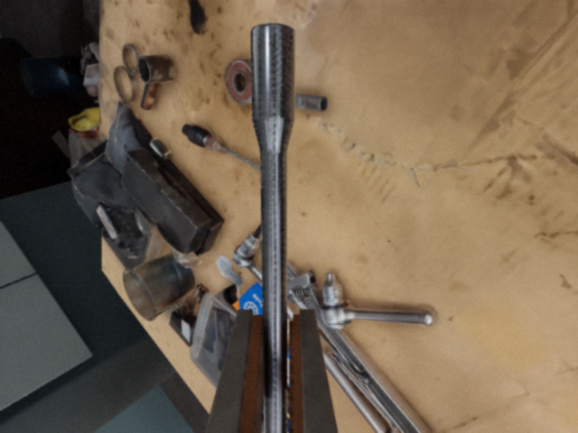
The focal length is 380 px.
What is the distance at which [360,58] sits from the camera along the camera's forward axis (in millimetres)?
273

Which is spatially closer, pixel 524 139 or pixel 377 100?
pixel 524 139

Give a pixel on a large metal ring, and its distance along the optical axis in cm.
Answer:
(130, 77), 47.5 cm

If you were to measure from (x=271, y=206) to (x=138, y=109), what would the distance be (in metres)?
0.470

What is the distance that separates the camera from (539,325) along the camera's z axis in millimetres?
256

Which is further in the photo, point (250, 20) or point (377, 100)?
point (250, 20)

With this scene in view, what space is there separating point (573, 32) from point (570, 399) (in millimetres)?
237

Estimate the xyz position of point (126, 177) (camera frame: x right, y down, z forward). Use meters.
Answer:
(-0.199, -0.048, 0.463)

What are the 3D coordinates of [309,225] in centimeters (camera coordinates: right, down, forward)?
(2.0, 0.8, 36.8)

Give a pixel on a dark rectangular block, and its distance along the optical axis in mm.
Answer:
(197, 227), 422 mm

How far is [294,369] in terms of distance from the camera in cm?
9.5

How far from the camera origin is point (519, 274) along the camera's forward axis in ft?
0.831

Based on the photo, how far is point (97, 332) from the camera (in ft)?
3.139

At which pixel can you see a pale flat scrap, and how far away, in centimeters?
(230, 272), 48.7 centimeters

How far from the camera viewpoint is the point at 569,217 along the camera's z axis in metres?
0.223

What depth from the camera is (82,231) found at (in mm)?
1153

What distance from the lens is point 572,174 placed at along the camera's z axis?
0.704 ft

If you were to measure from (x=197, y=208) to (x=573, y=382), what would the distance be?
1.219ft

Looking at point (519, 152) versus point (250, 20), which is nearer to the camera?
point (519, 152)

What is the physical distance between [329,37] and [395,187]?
124 mm
